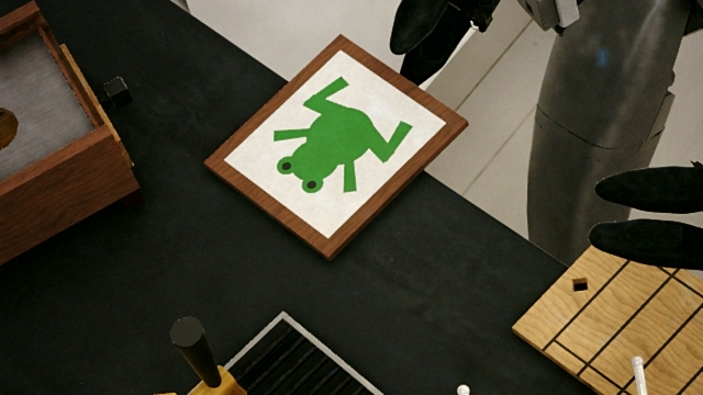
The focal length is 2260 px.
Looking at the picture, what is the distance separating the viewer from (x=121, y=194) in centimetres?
159.8

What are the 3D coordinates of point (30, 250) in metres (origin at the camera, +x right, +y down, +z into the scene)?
(-0.230, 0.038, 1.618)

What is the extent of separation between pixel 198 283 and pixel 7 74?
8.28 inches

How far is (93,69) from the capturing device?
169.7 cm

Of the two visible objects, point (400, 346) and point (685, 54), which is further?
point (685, 54)

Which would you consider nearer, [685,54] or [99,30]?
[99,30]

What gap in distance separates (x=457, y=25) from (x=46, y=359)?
38.9 cm

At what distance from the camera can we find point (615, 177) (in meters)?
1.290

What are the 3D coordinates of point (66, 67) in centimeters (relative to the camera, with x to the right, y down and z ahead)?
(-20.4, -9.3, 162.1)

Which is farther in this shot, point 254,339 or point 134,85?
point 134,85

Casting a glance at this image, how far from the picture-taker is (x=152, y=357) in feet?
5.077

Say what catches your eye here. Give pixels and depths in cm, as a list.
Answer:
- green frog panel (278, 158): 160.8 cm
- beer tap (238, 365): 150.6 cm

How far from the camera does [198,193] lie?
1614mm

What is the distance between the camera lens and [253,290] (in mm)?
1560

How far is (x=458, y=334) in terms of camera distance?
1507mm

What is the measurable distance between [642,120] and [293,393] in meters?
0.447

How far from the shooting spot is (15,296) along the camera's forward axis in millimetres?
1599

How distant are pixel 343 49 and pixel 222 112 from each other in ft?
0.325
